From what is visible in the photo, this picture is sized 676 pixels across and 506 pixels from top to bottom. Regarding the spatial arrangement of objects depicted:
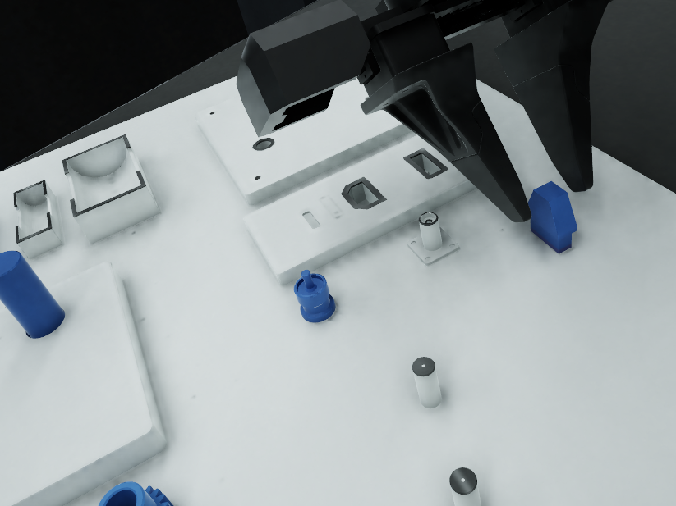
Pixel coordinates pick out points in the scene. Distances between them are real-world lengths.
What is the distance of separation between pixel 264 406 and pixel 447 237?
4.17 inches

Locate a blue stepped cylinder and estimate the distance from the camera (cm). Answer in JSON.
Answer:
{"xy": [306, 292], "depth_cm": 25.3}

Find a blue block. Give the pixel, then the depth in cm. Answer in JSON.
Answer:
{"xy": [549, 228], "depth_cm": 25.0}

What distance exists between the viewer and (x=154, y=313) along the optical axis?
28.4 cm

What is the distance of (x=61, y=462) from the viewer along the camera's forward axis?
0.725 feet

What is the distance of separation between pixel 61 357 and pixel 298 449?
0.11 meters

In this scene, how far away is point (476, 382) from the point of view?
222 mm

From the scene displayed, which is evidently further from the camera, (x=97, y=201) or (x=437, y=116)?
(x=97, y=201)

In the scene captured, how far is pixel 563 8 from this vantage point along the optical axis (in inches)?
8.46

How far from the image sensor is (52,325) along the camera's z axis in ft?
0.88

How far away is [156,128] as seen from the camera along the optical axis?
0.41 metres

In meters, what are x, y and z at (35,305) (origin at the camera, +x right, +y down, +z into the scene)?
(-0.123, 0.021, 0.260)

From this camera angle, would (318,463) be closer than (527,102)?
Yes

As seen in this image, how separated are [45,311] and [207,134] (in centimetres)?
15.3

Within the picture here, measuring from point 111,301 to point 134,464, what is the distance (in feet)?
0.25

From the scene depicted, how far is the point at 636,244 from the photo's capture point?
249 mm

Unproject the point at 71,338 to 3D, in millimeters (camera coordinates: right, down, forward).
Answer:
(-110, 35, 264)

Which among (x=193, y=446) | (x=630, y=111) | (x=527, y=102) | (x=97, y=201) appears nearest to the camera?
(x=193, y=446)

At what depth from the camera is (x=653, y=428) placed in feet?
0.64
